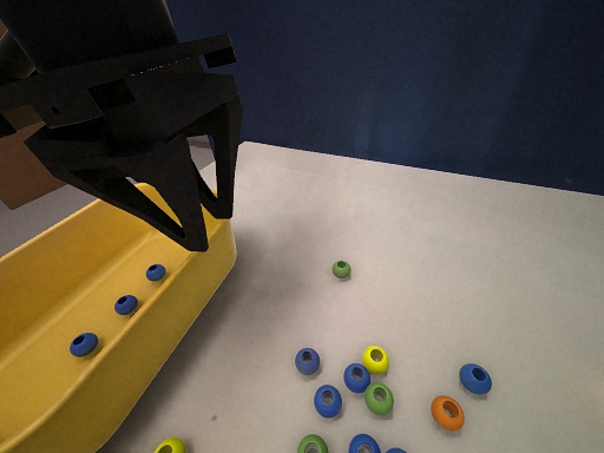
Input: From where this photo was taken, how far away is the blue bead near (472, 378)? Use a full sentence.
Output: The blue bead near (472, 378) appears at a camera distance of 173 mm.
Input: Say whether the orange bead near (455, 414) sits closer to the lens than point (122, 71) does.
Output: Nope
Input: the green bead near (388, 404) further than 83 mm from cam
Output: Yep
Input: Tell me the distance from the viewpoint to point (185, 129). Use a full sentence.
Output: From the viewpoint of this photo, point (185, 129) is 150 mm away.
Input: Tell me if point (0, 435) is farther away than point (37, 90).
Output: Yep
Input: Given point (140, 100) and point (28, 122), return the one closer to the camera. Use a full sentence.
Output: In the depth comparison of point (140, 100) and point (28, 122), the closer one is point (140, 100).
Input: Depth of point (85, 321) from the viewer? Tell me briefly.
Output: Point (85, 321) appears at a camera distance of 243 mm.
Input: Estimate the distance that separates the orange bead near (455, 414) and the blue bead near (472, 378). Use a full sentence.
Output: The estimated distance from the blue bead near (472, 378) to the orange bead near (455, 414) is 26 mm.
